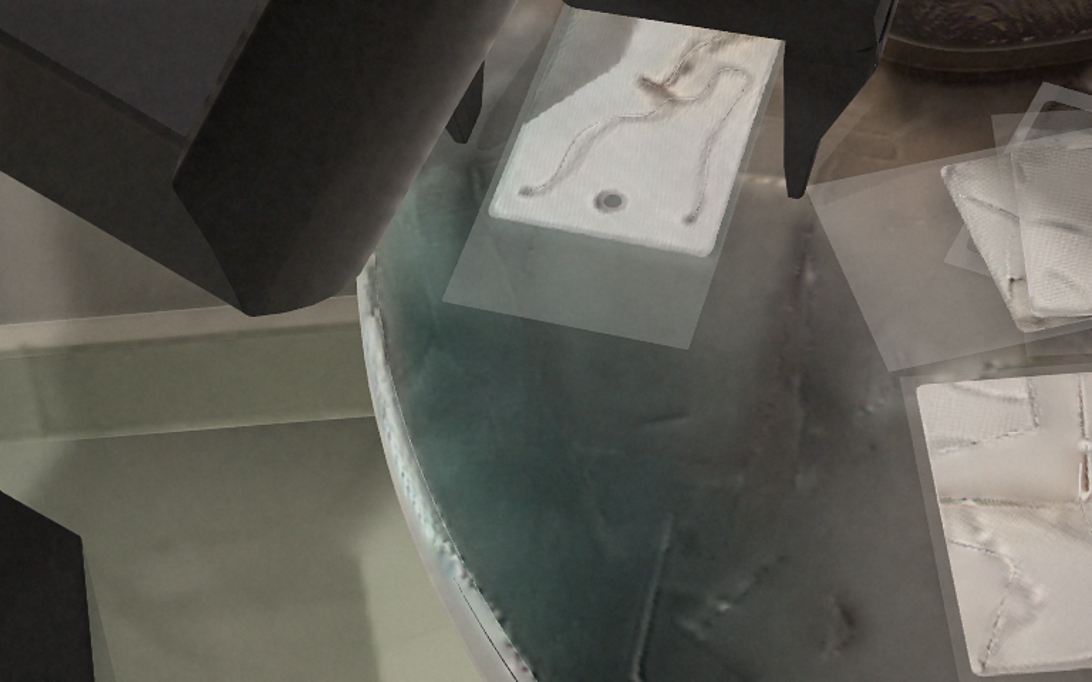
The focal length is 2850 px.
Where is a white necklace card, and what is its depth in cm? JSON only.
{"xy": [579, 198], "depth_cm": 69.5}
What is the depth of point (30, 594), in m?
1.288
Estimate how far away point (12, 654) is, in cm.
126.6
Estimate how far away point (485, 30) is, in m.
0.267
